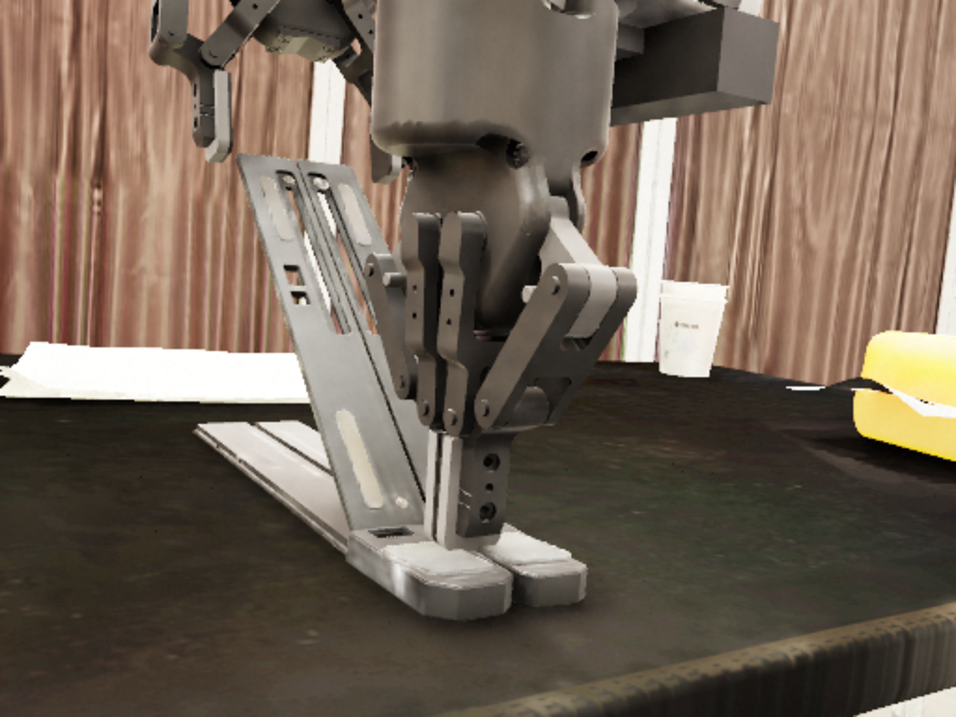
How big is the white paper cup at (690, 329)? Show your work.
True size ≈ 8.6 cm
Edges: (687, 376), (693, 298)
Apparent size = √((693 - 687)² + (376 - 298)²) = 78 px
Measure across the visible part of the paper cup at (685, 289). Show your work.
True size ≈ 6.6 cm
Edges: (663, 288), (725, 293)
Apparent size = √((725 - 663)² + (293 - 288)²) = 62 px
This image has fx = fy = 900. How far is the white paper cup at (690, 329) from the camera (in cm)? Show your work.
Distance from the camera = focal length · true size / apparent size = 900 · 8.6 / 78 = 99.2 cm
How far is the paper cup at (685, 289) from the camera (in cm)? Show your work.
Distance from the camera = focal length · true size / apparent size = 900 · 6.6 / 62 = 95.8 cm
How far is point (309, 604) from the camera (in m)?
0.270
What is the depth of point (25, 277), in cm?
108.3
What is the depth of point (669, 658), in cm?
25.1
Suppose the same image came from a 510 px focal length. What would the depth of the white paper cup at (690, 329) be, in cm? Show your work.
Distance from the camera = focal length · true size / apparent size = 510 · 8.6 / 78 = 56.2 cm
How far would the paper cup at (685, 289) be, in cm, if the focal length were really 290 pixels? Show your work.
Distance from the camera = focal length · true size / apparent size = 290 · 6.6 / 62 = 30.9 cm
